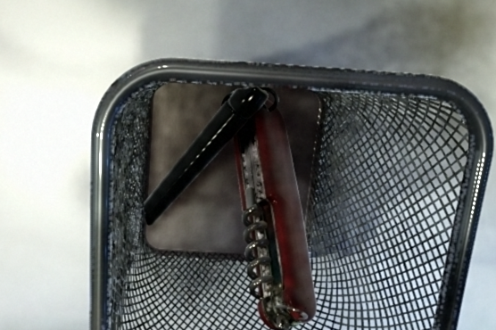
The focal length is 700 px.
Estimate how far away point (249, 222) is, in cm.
23.7
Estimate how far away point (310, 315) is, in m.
0.223
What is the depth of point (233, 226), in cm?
28.6
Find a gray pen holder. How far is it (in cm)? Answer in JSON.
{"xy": [183, 86], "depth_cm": 26.4}
